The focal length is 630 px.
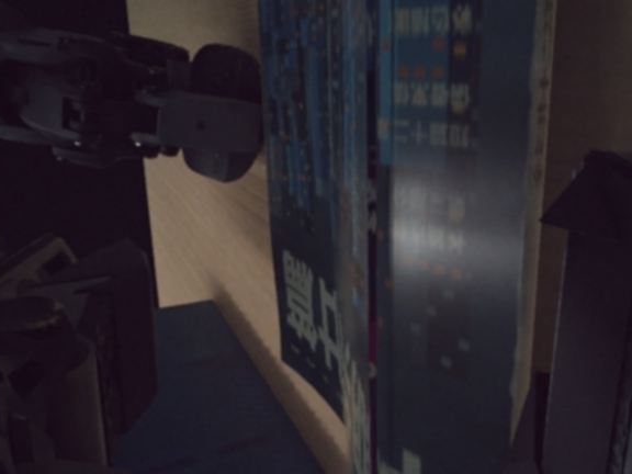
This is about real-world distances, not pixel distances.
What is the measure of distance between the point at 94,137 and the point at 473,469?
0.601ft

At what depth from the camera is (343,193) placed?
0.601ft

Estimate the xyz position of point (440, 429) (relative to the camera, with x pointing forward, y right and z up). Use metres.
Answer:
(0.132, 0.026, -0.041)

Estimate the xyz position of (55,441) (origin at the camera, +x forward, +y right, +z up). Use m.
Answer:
(0.059, -0.024, -0.019)

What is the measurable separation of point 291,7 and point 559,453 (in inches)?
7.11

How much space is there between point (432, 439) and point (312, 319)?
0.431ft

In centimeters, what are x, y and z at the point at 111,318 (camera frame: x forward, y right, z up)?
(8.4, -2.7, -1.1)

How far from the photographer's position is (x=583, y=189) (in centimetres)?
8.0

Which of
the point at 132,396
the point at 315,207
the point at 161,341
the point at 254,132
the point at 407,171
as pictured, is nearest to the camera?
the point at 132,396

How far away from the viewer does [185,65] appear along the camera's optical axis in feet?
0.91

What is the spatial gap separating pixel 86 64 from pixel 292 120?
85mm

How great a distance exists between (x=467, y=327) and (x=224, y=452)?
0.676 ft

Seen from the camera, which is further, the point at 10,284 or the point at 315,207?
the point at 10,284

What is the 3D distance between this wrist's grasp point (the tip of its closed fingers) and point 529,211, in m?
0.04

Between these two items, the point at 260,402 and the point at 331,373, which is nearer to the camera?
the point at 331,373

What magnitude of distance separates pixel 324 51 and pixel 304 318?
117mm

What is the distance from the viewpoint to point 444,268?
0.12m

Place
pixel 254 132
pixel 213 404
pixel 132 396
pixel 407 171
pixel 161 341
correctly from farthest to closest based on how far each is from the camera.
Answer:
1. pixel 161 341
2. pixel 213 404
3. pixel 254 132
4. pixel 407 171
5. pixel 132 396

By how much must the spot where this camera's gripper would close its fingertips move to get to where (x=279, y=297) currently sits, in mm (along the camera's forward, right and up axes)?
(176, -22, -18)

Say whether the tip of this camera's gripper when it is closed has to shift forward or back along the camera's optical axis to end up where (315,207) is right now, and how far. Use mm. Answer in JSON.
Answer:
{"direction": "forward", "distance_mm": 120}

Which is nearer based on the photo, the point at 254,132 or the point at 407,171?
the point at 407,171

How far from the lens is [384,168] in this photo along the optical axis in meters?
0.13

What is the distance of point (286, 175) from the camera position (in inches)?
10.15

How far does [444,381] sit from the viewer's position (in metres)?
0.13

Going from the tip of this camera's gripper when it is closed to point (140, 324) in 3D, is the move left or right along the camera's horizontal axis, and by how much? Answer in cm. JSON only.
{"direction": "left", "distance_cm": 3.0}

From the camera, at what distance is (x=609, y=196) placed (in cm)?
7.7

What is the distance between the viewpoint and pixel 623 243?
0.07 metres
